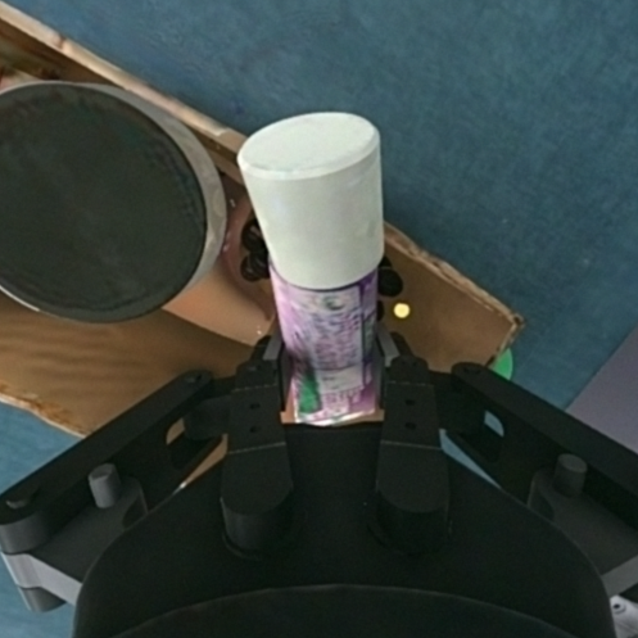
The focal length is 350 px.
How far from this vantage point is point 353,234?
0.084m

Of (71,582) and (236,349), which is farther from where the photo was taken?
(236,349)

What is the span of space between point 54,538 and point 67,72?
20.3 centimetres

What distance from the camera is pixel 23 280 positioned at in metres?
0.099

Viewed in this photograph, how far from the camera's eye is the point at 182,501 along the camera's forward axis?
68 millimetres

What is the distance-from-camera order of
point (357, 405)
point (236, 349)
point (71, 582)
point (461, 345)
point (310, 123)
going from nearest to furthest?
point (71, 582), point (310, 123), point (461, 345), point (357, 405), point (236, 349)

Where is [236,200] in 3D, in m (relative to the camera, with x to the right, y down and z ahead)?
(-0.050, -0.074, 0.212)

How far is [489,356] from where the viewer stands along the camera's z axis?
12.8cm

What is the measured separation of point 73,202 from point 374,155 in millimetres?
83

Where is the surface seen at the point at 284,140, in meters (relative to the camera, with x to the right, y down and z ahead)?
(-0.008, -0.043, 0.082)

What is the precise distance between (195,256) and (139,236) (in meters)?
0.017

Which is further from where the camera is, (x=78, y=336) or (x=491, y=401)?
(x=78, y=336)

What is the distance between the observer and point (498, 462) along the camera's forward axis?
0.094 m

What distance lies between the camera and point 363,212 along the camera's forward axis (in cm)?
8.1

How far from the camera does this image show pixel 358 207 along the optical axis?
0.079 metres

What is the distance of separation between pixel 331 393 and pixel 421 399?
77 millimetres

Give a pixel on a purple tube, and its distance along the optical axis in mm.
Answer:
[338,326], 111 mm

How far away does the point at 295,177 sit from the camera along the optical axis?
71 millimetres
